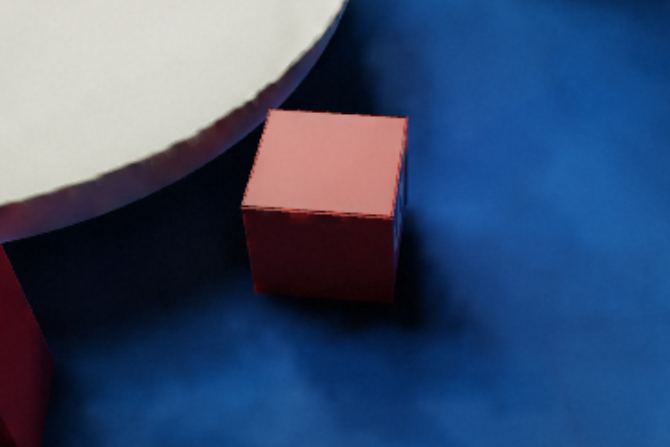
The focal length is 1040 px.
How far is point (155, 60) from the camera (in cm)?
27.7
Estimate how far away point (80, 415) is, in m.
0.201
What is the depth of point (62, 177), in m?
0.244
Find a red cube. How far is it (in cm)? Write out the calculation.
Pixel: (313, 188)
Edge pixels: (317, 297), (330, 112)
Size in the image = √((330 − 317)² + (297 − 112)²) = 185 px
Real size ≈ 4.0 cm
Distance = focal length × real size ÷ size in the image = 1040 × 4.0 ÷ 185 = 22.5 cm
